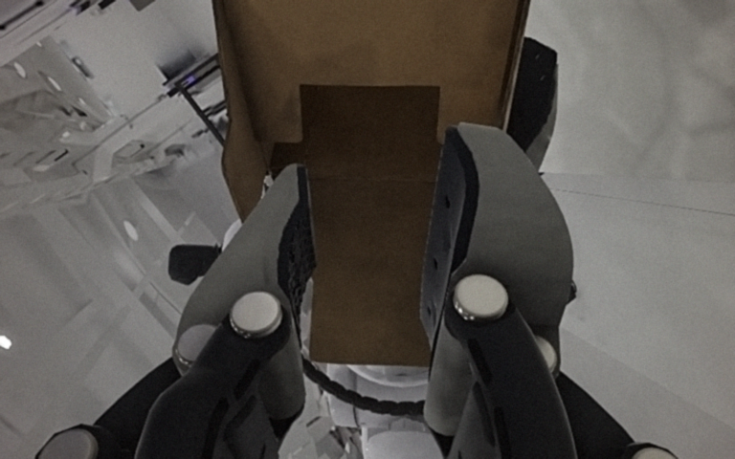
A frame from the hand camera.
Euclidean distance to the point at <273, 52> from fingertips - 5.1 centimeters
the point at <694, 12> vs the point at <620, 86> nearest fingers - the point at <694, 12>
